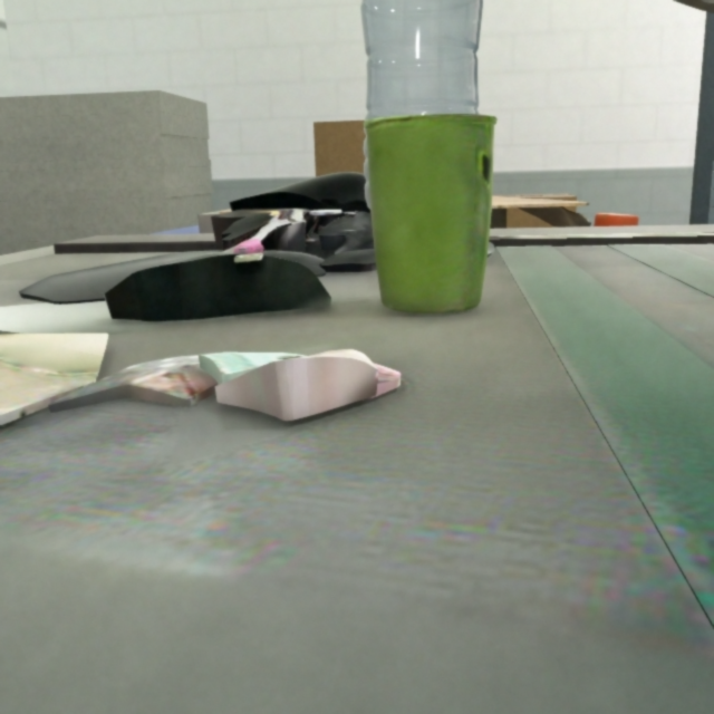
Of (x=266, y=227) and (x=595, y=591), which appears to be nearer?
(x=595, y=591)

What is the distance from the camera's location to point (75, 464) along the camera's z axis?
0.670 ft

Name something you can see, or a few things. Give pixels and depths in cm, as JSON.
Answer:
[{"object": "black pouch", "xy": [210, 286], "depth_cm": 40.1}, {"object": "green cup", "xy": [407, 184], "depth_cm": 37.9}]

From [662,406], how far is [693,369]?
51mm

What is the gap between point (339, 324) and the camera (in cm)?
38.4

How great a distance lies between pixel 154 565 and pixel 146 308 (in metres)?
0.266

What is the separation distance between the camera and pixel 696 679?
4.42 inches

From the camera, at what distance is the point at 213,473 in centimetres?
19.5

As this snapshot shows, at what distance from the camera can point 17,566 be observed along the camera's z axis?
15.1cm

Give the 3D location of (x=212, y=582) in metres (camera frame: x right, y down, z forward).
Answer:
(-0.028, 0.044, 0.143)

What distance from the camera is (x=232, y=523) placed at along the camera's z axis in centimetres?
16.7

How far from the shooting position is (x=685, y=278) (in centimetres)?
50.0

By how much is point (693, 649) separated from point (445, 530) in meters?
0.055

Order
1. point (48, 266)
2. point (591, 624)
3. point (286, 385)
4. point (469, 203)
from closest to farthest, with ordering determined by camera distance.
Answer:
1. point (591, 624)
2. point (286, 385)
3. point (469, 203)
4. point (48, 266)

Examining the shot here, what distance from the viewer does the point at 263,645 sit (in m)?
0.123

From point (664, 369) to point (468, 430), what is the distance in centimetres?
10.2

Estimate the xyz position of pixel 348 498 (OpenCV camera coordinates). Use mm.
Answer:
(-2, 34, 178)

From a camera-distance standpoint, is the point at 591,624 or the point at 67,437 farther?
the point at 67,437
